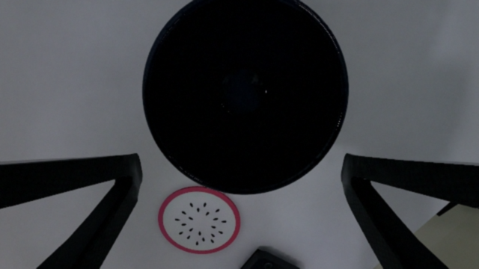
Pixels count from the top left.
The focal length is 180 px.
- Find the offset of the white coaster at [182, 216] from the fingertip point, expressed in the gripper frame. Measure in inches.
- 2.7 inches to the left, 4.6 inches down, 3.8 inches forward
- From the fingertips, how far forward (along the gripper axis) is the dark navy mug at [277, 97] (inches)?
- 2.8 inches
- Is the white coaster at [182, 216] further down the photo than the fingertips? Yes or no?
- Yes
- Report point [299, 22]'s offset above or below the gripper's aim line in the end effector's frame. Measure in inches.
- 2.4 inches up
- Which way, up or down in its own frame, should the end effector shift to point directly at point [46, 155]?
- Down
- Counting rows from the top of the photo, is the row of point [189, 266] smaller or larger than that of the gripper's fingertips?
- Larger
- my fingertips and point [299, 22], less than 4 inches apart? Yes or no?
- Yes
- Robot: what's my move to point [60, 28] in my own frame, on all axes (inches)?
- 6.2 inches to the left, 3.2 inches up, 4.0 inches forward
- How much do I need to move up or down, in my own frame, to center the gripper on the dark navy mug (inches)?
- 1.0 inches up
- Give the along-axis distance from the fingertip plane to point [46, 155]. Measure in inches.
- 3.9 inches
